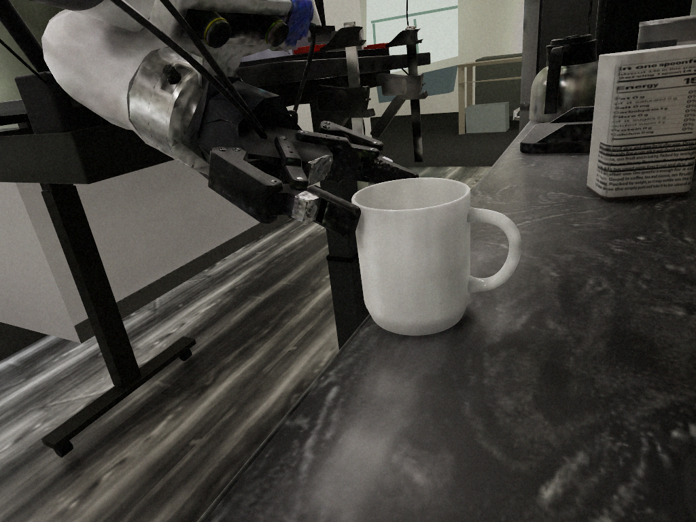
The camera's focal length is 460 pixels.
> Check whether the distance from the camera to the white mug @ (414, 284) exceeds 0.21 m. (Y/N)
Y
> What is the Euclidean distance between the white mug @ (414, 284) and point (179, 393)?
1.636 m
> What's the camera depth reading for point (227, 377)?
1.758 m
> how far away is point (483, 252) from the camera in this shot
0.423 m
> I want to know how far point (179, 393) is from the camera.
1.703 m
